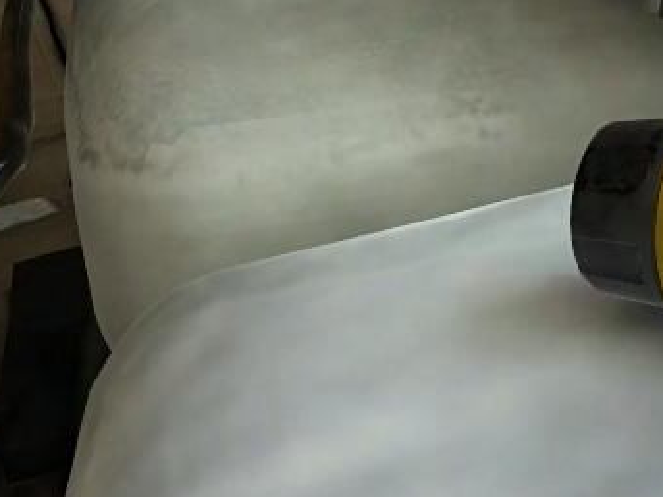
Q: Measure the straight-line distance from the point at <609, 193> to the point at <41, 361>.
(A) 17.7 inches
(B) 34.7 inches
A: B
Q: depth of the point at <586, 195>
(A) 20.9 inches
(B) 11.4 inches
A: B
Q: Where along the depth axis is the point at <584, 272>, counting from the camera?
(A) 24.1 inches
(B) 5.8 inches
(C) 49.5 inches
(D) 11.8 inches
A: D
Q: what is distance of the point at <41, 361> to the camera
(A) 85.8 inches
(B) 42.6 inches
A: B
Q: Give me the depth of the point at <29, 128>.
(A) 8.2 inches
(B) 15.8 inches
(C) 4.2 inches
(D) 2.2 inches
A: B
